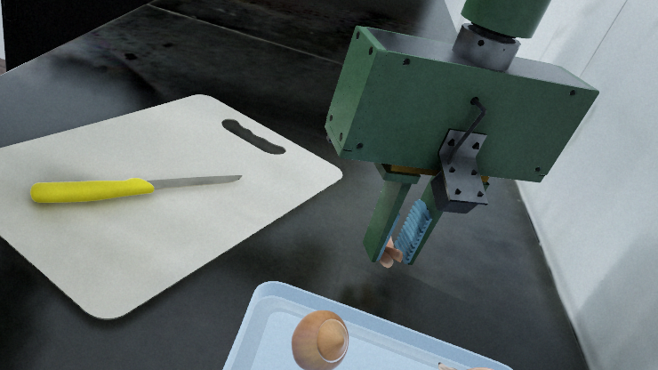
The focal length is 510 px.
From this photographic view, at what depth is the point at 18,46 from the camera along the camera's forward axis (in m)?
1.408

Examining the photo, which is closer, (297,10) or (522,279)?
(522,279)

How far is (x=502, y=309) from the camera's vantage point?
43.3 centimetres

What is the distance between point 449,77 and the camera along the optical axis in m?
0.307

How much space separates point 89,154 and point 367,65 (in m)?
0.277

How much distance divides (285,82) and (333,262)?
0.372 meters

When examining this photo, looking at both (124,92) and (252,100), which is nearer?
(124,92)

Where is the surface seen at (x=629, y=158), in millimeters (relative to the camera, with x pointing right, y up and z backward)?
(245, 21, -448)

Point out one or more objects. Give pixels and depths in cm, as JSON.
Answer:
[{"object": "small orange brown onion", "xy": [319, 343], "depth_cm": 29.5}, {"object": "white cutting board", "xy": [79, 248], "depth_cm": 33.8}, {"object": "knife", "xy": [44, 194], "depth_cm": 36.0}]

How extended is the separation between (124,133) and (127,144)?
0.066ft

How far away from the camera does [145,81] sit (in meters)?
0.596

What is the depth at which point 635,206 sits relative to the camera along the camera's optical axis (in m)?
0.418

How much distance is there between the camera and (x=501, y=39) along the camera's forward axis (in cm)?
31.5

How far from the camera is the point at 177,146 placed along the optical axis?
48.9 cm

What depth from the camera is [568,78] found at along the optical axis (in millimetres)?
347

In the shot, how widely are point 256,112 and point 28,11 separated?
1.125m

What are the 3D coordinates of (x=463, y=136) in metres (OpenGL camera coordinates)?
(0.081, 0.029, -0.324)

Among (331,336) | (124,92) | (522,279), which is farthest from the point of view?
(124,92)
